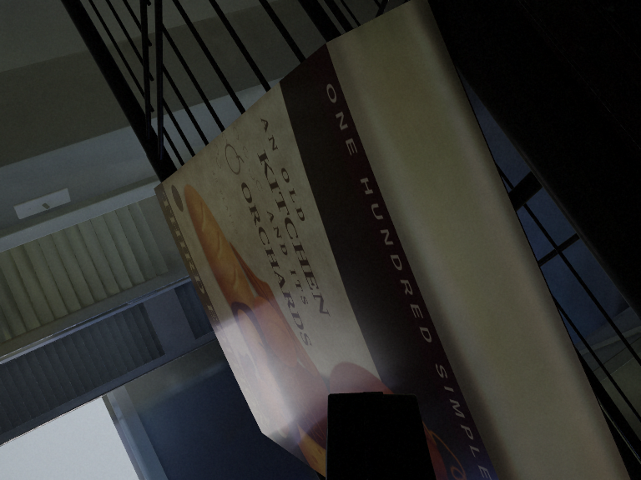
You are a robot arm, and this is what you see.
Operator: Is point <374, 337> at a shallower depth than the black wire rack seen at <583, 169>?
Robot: Nope
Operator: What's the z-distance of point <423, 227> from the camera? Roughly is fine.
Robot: 12 cm
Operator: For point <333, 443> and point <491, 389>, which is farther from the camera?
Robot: Point <491, 389>
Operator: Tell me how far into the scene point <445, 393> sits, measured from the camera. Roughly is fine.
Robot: 12 cm
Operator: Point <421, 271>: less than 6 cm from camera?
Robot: Nope
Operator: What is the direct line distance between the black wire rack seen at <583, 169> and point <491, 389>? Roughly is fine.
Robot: 5 cm
